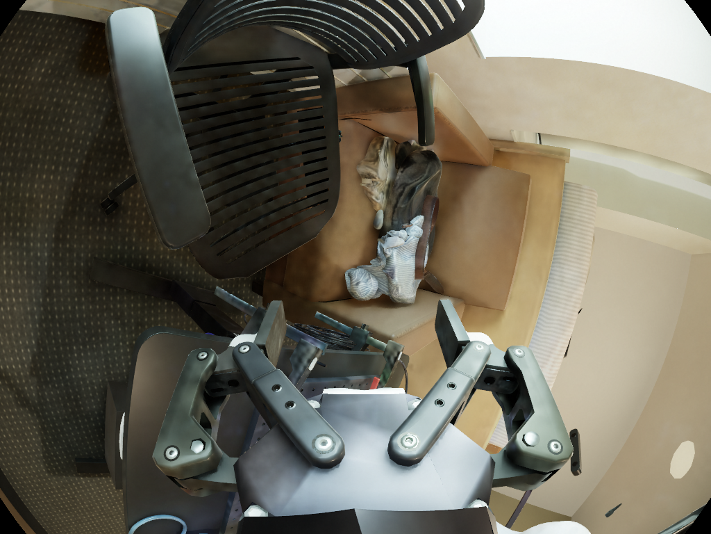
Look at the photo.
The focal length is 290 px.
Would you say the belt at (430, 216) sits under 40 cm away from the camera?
No.
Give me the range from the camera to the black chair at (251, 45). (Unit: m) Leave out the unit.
0.464
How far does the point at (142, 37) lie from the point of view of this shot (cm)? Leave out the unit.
14.8
